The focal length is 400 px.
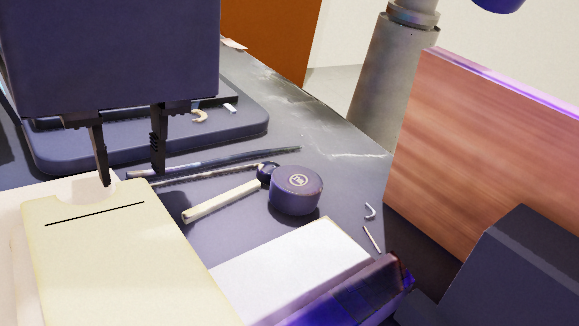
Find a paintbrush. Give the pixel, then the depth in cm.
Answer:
[239, 156], 45.0 cm

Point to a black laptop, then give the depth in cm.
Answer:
[2, 94], 35.9 cm

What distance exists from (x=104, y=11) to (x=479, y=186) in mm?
305

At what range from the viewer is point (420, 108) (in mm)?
323

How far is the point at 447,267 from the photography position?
0.375m

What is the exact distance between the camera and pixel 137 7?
282 mm

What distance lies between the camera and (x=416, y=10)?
0.949 m

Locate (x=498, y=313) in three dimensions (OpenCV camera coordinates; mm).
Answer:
(136, 98, 257)

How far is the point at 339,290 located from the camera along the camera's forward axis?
29.0cm

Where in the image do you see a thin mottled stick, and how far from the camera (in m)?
(225, 170), 0.427 m

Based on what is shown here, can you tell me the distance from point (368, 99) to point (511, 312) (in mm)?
864

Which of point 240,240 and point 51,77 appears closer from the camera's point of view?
point 51,77

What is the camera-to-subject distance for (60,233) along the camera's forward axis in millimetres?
295

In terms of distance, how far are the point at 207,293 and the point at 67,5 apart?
0.206 m

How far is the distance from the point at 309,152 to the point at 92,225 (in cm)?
26.7

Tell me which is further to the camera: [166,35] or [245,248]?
[245,248]

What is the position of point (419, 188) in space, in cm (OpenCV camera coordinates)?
(12.4, 2.4, 37.8)

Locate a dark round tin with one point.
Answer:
(300, 188)

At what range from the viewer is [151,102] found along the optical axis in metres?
0.319

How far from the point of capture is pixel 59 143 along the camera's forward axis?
1.276ft

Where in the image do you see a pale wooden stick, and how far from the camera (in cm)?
(224, 201), 38.3 cm

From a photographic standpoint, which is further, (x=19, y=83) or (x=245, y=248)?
(x=245, y=248)
